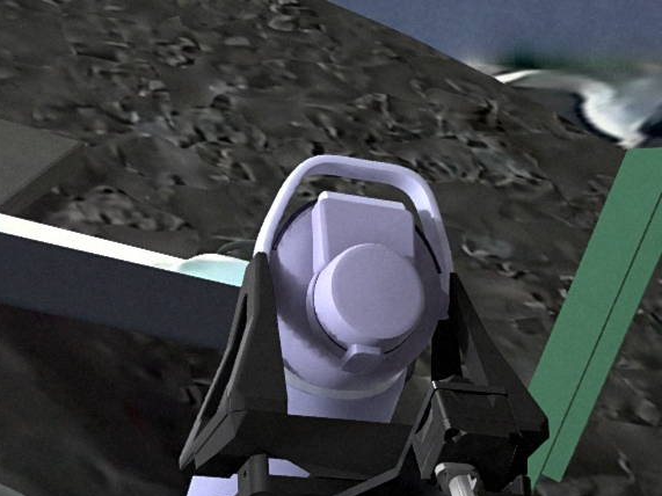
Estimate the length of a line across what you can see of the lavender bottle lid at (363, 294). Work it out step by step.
Real size ≈ 8.5 cm
Endpoints: (326, 155), (386, 381)
Size in the image = sqrt((386 - 326)^2 + (381 - 155)^2) = 234 px
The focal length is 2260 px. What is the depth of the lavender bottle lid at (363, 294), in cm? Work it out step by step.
Depth = focal length * real size / size in the image = 2260 * 8.5 / 234 = 82.1 cm
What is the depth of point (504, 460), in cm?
70.0
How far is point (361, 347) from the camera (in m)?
0.794
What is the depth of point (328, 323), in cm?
79.5
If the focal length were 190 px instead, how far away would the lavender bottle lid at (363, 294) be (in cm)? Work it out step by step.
Depth = focal length * real size / size in the image = 190 * 8.5 / 234 = 6.9 cm
